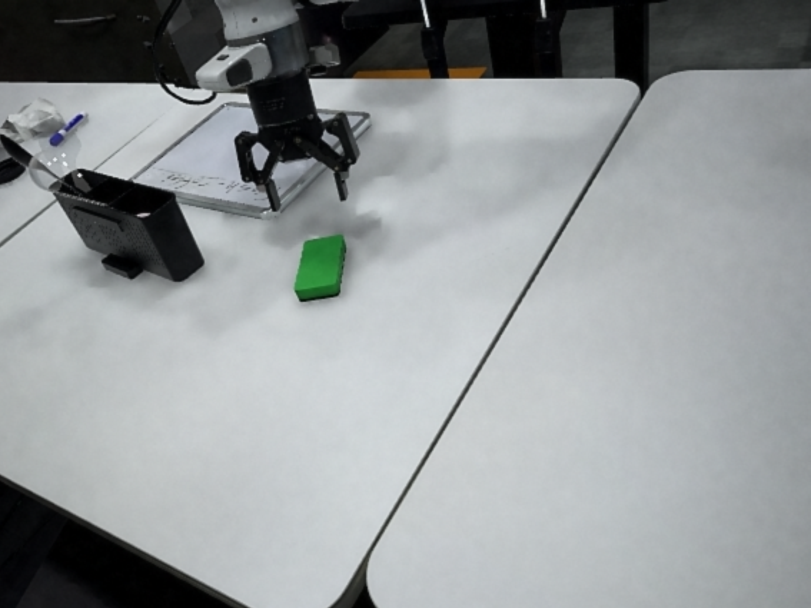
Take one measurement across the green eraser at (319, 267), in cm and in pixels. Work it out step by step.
True size ≈ 5.9 cm
Edges: (299, 265), (343, 271)
Apparent size = sqrt((343 - 299)^2 + (271 - 265)^2) = 44 px
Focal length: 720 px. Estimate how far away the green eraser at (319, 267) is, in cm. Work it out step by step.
Depth = focal length * true size / apparent size = 720 * 5.9 / 44 = 96.5 cm
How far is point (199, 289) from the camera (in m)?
0.983
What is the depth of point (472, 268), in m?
0.856
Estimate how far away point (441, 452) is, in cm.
67.4
